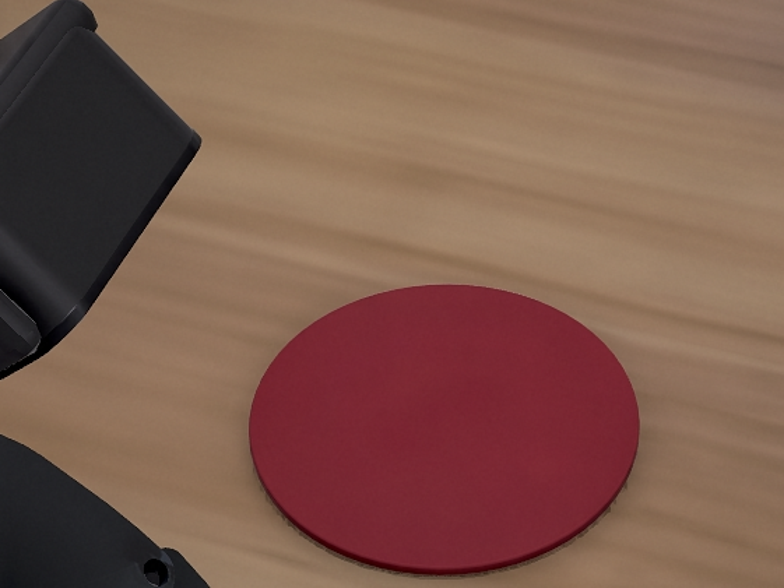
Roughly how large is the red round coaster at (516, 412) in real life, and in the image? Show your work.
Actual size ~ 9.0 cm
Edge pixels: (248, 429), (639, 429)
Size in pixels = 639 - 248 = 391 px
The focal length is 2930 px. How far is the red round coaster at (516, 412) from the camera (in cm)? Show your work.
Depth = focal length * actual size / size in pixels = 2930 * 9.0 / 391 = 67.4 cm
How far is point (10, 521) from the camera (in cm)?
44.4
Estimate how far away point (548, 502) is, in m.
0.656
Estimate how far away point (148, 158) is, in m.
0.362
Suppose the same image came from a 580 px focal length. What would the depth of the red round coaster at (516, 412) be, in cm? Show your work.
Depth = focal length * actual size / size in pixels = 580 * 9.0 / 391 = 13.4 cm
